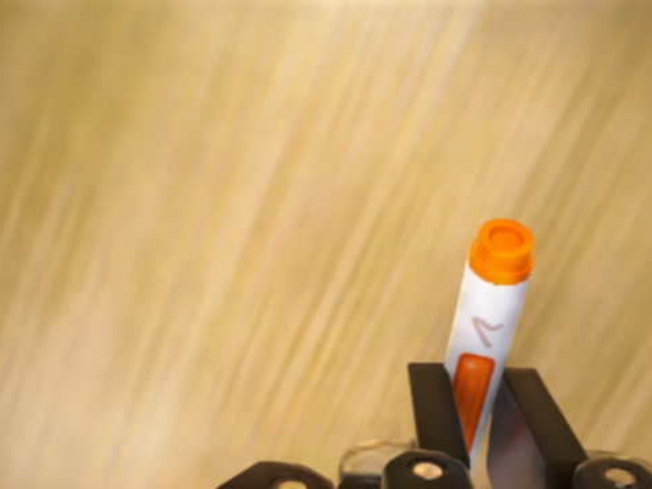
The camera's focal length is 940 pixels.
Can you tell how far the marker at (480, 344) is from the camera?

15.3 centimetres

please estimate depth for point (368, 347)

26.6 centimetres

Camera-to-point (414, 408) range?

14.9 centimetres

Nearer to camera: point (243, 429), or point (457, 6)?

point (457, 6)

Work out how far point (622, 208) is from the camera's viewpoint.

24.9 centimetres

What distance is point (371, 425) from the camera at?

27.5 centimetres

Kindly provide the distance between the marker at (480, 344) and point (622, 208).

11.3 centimetres

Depth reading at point (219, 116)?

24.7 centimetres

